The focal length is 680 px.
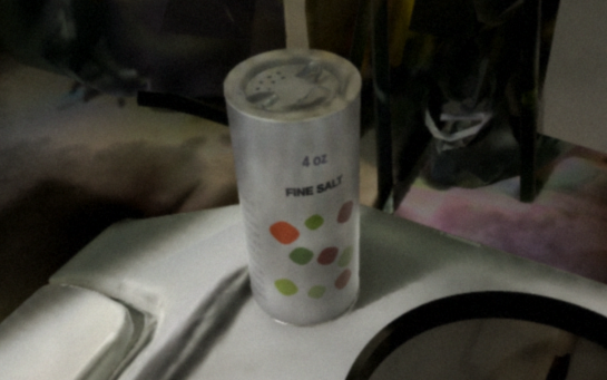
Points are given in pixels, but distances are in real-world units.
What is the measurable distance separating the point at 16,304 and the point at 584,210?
1298 mm

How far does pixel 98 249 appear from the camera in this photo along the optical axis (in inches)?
14.63

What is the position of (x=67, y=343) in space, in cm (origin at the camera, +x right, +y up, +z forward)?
(-9.5, -6.2, 27.7)

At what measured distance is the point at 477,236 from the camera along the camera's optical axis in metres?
1.561

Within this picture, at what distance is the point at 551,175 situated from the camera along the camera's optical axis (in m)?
1.715

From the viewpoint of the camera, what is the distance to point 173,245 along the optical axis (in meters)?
0.324

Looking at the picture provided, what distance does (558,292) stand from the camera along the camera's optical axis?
0.249 meters

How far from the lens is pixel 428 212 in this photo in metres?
1.632

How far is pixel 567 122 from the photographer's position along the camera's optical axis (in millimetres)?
1530

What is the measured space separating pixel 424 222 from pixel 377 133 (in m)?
0.246

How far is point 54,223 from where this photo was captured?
5.456 ft

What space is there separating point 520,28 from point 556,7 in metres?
0.105

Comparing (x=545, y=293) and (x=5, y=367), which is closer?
(x=545, y=293)

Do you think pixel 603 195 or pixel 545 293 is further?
pixel 603 195

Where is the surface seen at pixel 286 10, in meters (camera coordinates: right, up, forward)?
(-0.038, 0.405, 1.541)

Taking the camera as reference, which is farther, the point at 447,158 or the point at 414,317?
the point at 447,158

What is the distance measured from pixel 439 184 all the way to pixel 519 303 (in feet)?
5.078
